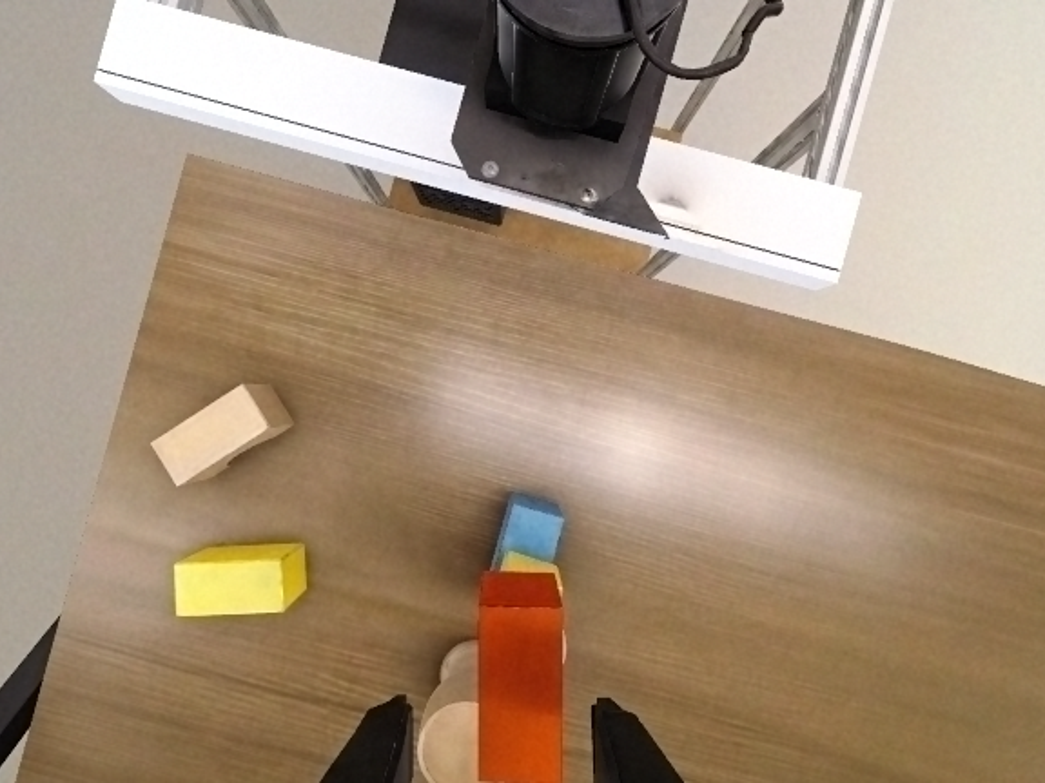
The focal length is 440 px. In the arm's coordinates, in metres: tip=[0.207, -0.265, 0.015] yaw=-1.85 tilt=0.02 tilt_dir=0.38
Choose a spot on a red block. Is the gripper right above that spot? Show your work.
Red block: at (521, 675)
Going straight down, the gripper lands at: (503, 687)
Error right in the image ≈ 0.006 m
Error up in the image ≈ 0.005 m
Image right, in the arm's axes = (cos(yaw), sin(yaw)) = (cos(-1.85), sin(-1.85)) = (-0.276, -0.961)
Image up, in the arm's axes = (-sin(yaw), cos(yaw)) = (0.961, -0.276)
Move = error right × image right + error up × image up = 0.006 × (-0.276, -0.961) + 0.005 × (0.961, -0.276) = (0.003, -0.007) m
Target = tip + move = (0.207, -0.265) + (0.003, -0.007) = (0.210, -0.272) m
Length of the move = √(0.003² + (-0.007)²) = 0.008 m
Lined up (within 0.02 m)? 0.008 < 0.02, so yes
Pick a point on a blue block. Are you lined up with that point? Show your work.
Blue block: at (543, 526)
Going straight down, the gripper lands at: (503, 687)
Error right in the image ≈ 0.021 m
Error up in the image ≈ 0.029 m
Image right, in the arm's axes = (cos(yaw), sin(yaw)) = (cos(-1.85), sin(-1.85)) = (-0.276, -0.961)
Image up, in the arm's axes = (-sin(yaw), cos(yaw)) = (0.961, -0.276)
Move = error right × image right + error up × image up = 0.021 × (-0.276, -0.961) + 0.029 × (0.961, -0.276) = (0.022, -0.028) m
Target = tip + move = (0.207, -0.265) + (0.022, -0.028) = (0.229, -0.293) m
Length of the move = √(0.022² + (-0.028)²) = 0.036 m
Lined up (within 0.02 m)? 0.036 ≥ 0.02, so no
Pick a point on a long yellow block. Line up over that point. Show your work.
Long yellow block: at (196, 584)
Going straight down, the gripper lands at: (503, 687)
Error right in the image ≈ -0.171 m
Error up in the image ≈ -0.005 m (as if seen from straight overhead; perspective puts the point's pixel above the landing spot)
Image right, in the arm's axes = (cos(yaw), sin(yaw)) = (cos(-1.85), sin(-1.85)) = (-0.276, -0.961)
Image up, in the arm's axes = (-sin(yaw), cos(yaw)) = (0.961, -0.276)
Move = error right × image right + error up × image up = -0.171 × (-0.276, -0.961) + (-0.005) × (0.961, -0.276) = (0.042, 0.166) m
Target = tip + move = (0.207, -0.265) + (0.042, 0.166) = (0.249, -0.099) m
Length of the move = √(0.042² + 0.166²) = 0.171 m
Lined up already (within 0.02 m)? 0.171 ≥ 0.02, so no
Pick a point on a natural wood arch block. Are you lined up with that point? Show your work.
Natural wood arch block: at (244, 428)
Going straight down, the gripper lands at: (503, 687)
Error right in the image ≈ -0.145 m
Error up in the image ≈ 0.081 m
Image right, in the arm's axes = (cos(yaw), sin(yaw)) = (cos(-1.85), sin(-1.85)) = (-0.276, -0.961)
Image up, in the arm's axes = (-sin(yaw), cos(yaw)) = (0.961, -0.276)
Move = error right × image right + error up × image up = -0.145 × (-0.276, -0.961) + 0.081 × (0.961, -0.276) = (0.118, 0.117) m
Target = tip + move = (0.207, -0.265) + (0.118, 0.117) = (0.325, -0.148) m
Length of the move = √(0.118² + 0.117²) = 0.166 m
Lined up (within 0.02 m)? 0.166 ≥ 0.02, so no
